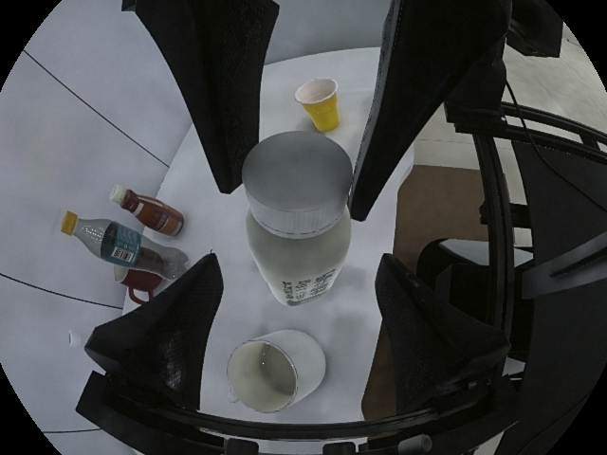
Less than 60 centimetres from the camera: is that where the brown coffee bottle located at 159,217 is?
Yes
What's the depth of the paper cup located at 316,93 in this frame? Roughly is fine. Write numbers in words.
Thirty-six centimetres
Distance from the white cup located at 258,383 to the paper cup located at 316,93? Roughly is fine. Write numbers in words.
Forty-six centimetres
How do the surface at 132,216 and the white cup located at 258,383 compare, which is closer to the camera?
The white cup located at 258,383
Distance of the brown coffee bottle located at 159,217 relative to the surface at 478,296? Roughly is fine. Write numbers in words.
Seventy-four centimetres
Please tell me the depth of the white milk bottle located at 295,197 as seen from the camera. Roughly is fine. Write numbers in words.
Seven centimetres
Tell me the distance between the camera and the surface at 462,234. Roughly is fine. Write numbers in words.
Eighty-five centimetres
